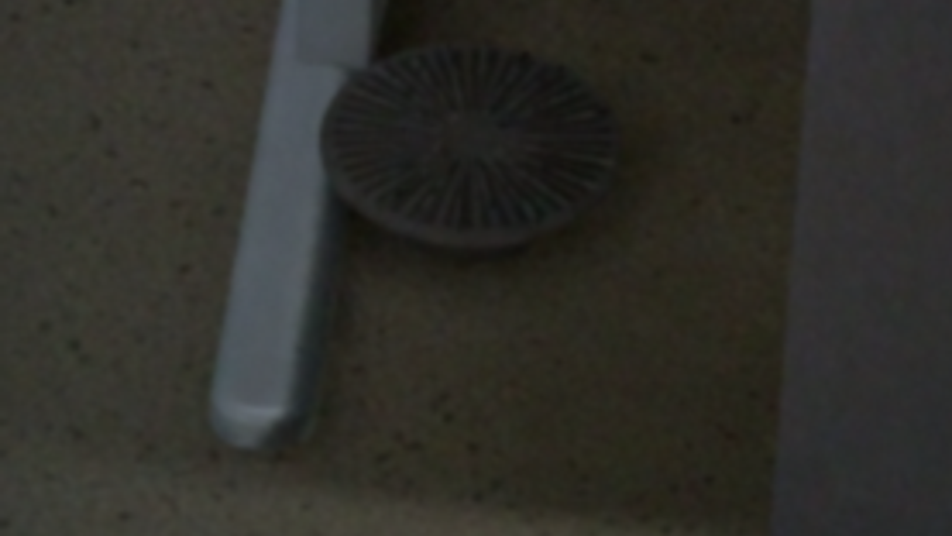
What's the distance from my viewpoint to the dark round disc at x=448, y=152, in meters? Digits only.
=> 4.41
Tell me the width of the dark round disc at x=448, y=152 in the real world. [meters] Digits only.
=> 0.19
